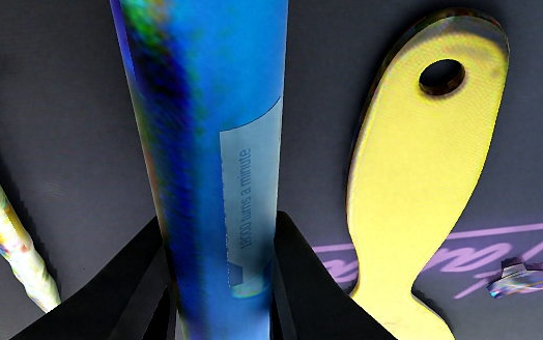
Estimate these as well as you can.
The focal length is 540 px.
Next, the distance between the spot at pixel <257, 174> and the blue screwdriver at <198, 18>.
25 millimetres.

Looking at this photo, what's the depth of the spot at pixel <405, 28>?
100 millimetres.

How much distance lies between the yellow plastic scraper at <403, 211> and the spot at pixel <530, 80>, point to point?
40 millimetres.

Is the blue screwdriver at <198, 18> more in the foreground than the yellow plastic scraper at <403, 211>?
Yep.

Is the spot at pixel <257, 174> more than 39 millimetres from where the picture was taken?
Yep.

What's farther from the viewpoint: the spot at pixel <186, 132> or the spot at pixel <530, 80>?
The spot at pixel <530, 80>.

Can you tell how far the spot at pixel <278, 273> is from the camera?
82 millimetres.

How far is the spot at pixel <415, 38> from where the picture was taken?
97 millimetres.

